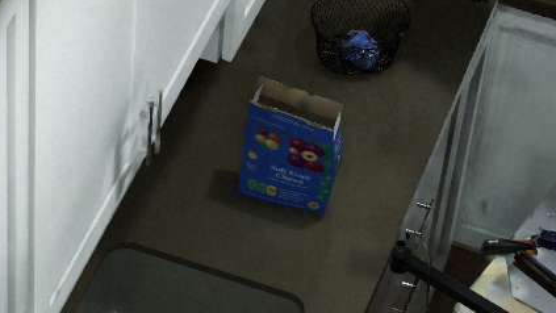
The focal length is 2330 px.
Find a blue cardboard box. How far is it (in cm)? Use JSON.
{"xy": [275, 167], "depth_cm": 430.8}
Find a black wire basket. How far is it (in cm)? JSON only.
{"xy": [330, 44], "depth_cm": 455.6}
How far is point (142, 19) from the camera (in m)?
3.37
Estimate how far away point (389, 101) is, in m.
4.59
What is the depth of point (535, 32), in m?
4.89
